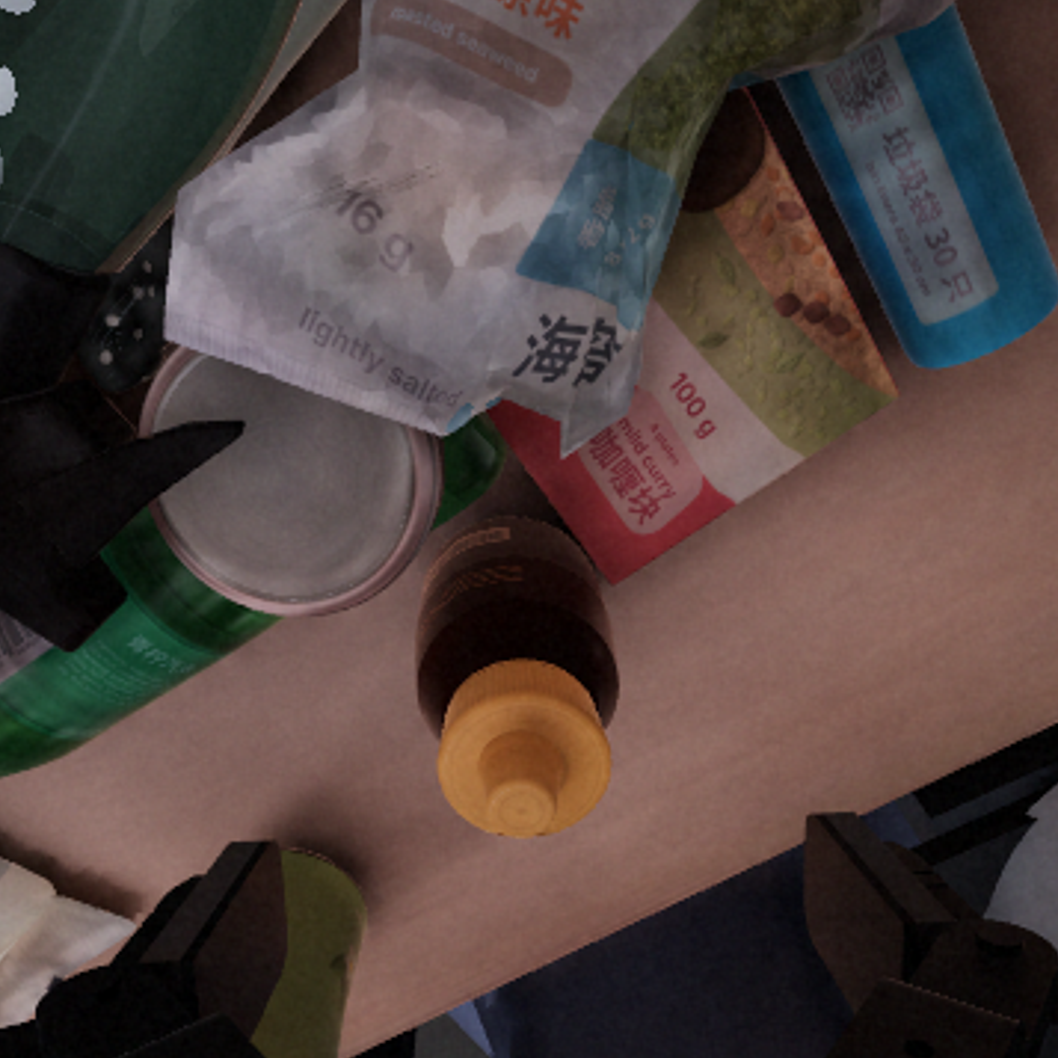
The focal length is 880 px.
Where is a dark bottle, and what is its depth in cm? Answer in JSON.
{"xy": [561, 620], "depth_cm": 22.8}
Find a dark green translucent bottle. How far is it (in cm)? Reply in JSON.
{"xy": [51, 200], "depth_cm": 17.4}
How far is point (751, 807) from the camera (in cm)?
34.7
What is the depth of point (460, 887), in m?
0.36
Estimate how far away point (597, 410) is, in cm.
22.9
